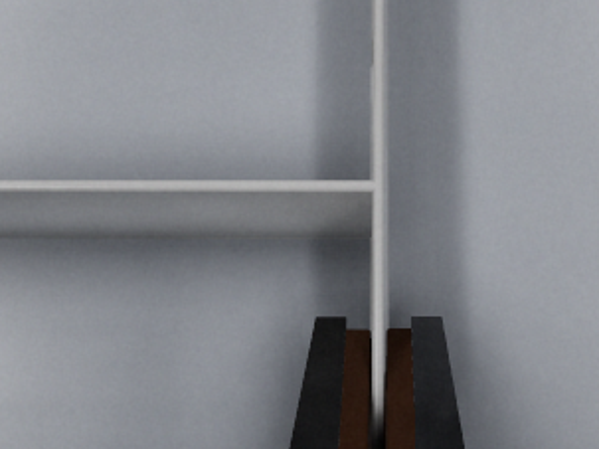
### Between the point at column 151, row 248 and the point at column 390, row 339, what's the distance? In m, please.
0.039

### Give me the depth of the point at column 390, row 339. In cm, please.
11.2

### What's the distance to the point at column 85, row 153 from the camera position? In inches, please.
5.4

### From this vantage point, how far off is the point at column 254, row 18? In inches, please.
5.5

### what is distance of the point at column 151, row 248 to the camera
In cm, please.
13.4

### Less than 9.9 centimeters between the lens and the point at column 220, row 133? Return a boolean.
False

